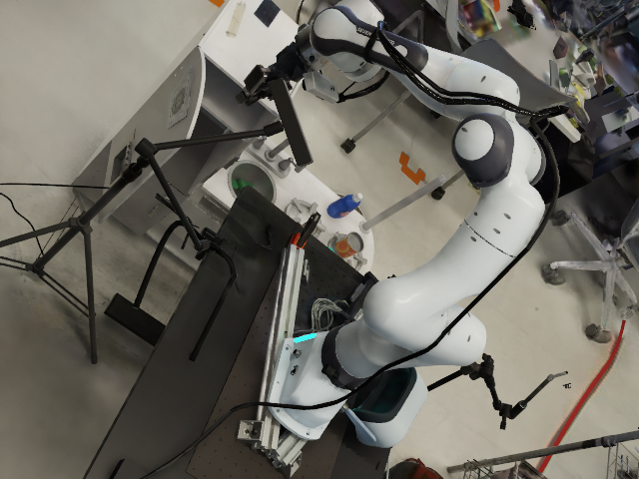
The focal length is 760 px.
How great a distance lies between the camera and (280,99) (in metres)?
1.439

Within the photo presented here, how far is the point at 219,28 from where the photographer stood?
1.788 m

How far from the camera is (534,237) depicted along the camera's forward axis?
1.256 meters

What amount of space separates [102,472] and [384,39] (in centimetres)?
89.2

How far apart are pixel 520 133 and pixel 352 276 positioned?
697mm

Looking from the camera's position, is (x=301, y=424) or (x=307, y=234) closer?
(x=301, y=424)

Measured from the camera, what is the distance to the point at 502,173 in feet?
4.062

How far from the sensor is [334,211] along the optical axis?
2296 mm

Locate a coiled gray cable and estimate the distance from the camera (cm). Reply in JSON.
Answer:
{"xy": [316, 322], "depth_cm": 169.2}

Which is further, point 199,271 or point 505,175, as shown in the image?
point 199,271

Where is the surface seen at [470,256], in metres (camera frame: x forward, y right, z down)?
(1.268, 0.252, 0.029)

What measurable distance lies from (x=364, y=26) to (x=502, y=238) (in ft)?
1.551

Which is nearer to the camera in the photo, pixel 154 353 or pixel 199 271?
pixel 154 353

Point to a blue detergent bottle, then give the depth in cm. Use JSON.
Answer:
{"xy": [343, 203], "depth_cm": 227.2}

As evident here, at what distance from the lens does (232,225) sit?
5.546 ft

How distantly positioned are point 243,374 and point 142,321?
2.462 feet

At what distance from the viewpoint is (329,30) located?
1.426 m

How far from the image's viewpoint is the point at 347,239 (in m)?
2.219

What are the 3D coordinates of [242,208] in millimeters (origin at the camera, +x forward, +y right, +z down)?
(1726, -176, -71)
